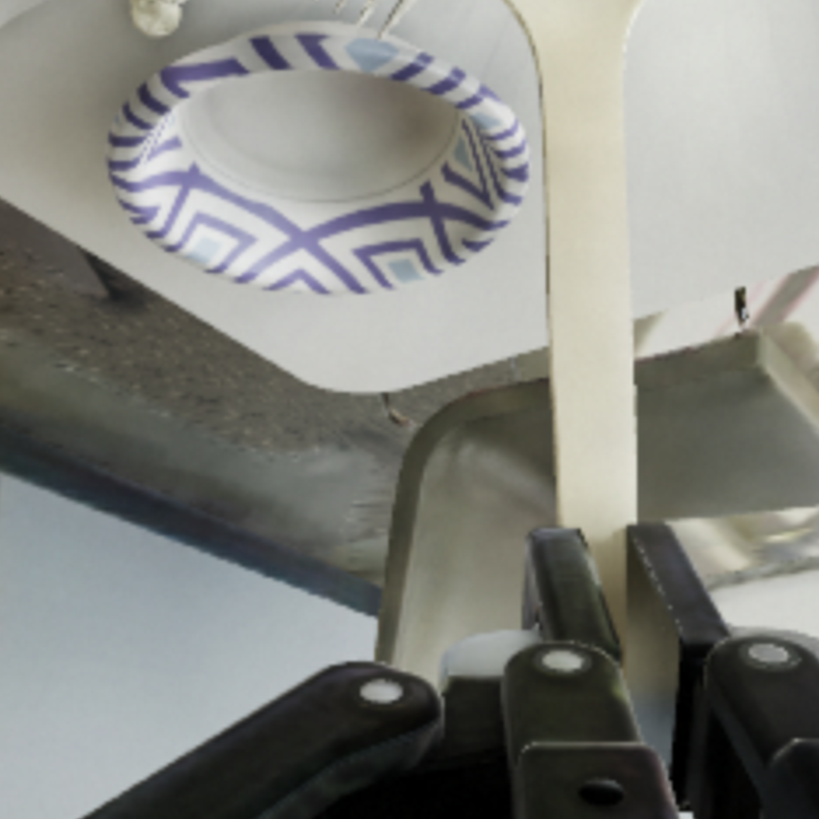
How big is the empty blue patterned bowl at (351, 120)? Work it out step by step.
True size ≈ 14.6 cm
Opposite edges: (105, 157), (531, 157)
Size in the image = 531 − 105 = 426 px
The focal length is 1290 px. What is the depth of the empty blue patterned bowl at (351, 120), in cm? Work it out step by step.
Distance = focal length × true size ÷ size in the image = 1290 × 14.6 ÷ 426 = 44.2 cm
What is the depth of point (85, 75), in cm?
45.1
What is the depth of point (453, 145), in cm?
48.4
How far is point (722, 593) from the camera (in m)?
1.080
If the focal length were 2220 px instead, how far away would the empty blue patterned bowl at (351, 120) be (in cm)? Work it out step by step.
Distance = focal length × true size ÷ size in the image = 2220 × 14.6 ÷ 426 = 76.1 cm
